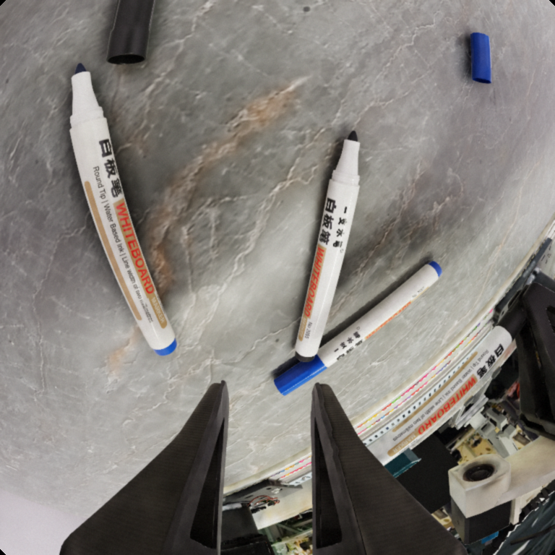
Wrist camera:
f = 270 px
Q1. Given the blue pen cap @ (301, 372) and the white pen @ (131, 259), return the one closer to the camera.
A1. Depth-wise, of the blue pen cap @ (301, 372) and the white pen @ (131, 259), the nearer is the white pen.

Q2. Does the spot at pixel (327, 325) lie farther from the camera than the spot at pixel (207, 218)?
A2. Yes

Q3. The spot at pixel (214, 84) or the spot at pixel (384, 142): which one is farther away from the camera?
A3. Seen from the camera, of the spot at pixel (214, 84) and the spot at pixel (384, 142) the further one is the spot at pixel (384, 142).

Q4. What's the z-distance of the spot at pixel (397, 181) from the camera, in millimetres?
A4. The spot at pixel (397, 181) sits 127mm from the camera.

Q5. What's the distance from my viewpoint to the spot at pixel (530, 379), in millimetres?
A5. The z-distance from the camera to the spot at pixel (530, 379) is 100mm.

